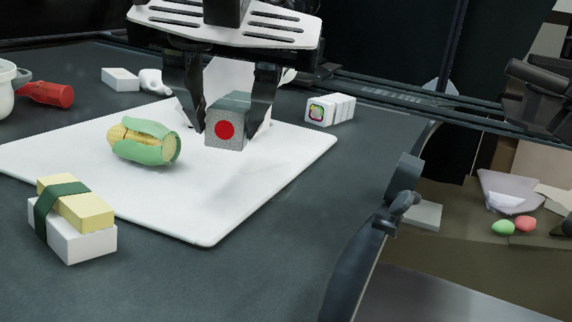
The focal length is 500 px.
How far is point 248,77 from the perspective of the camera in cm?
59.4

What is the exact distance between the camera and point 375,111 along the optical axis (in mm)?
901

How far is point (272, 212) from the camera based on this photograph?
47.4 cm

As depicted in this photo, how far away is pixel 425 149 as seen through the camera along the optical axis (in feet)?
3.798

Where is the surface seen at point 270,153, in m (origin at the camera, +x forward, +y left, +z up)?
(0.599, 0.018, 0.008)

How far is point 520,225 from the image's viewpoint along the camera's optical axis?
96.0cm

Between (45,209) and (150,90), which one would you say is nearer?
(45,209)

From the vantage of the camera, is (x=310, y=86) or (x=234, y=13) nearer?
(x=234, y=13)

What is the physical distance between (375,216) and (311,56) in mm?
180

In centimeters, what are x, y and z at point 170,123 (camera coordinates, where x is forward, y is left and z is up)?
(65.2, 15.0, 4.9)

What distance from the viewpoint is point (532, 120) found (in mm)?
873

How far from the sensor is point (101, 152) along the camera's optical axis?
53.1 centimetres

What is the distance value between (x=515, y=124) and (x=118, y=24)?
91.5cm

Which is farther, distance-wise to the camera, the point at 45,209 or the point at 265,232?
the point at 265,232

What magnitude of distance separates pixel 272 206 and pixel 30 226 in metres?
0.208

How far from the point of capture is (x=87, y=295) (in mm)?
325

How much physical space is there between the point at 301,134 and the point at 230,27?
31.7cm
